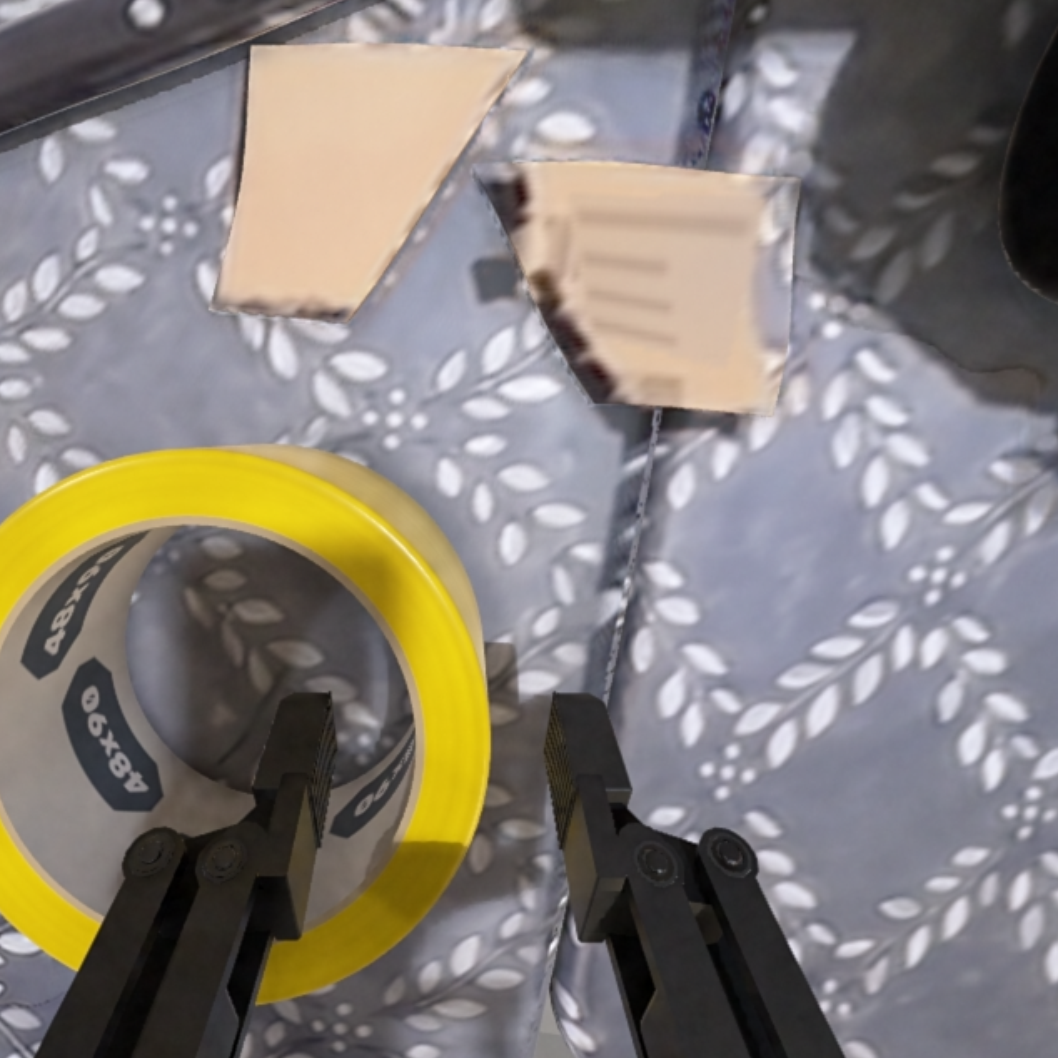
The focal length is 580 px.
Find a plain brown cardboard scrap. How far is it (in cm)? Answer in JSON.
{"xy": [371, 122], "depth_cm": 13.7}
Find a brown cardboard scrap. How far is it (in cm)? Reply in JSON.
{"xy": [658, 311], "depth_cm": 13.9}
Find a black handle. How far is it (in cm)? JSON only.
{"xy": [44, 67], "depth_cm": 13.1}
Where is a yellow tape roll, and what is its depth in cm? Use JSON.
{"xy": [42, 629], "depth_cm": 11.8}
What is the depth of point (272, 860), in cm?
7.8
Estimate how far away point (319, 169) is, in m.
0.14
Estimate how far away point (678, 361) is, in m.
0.14
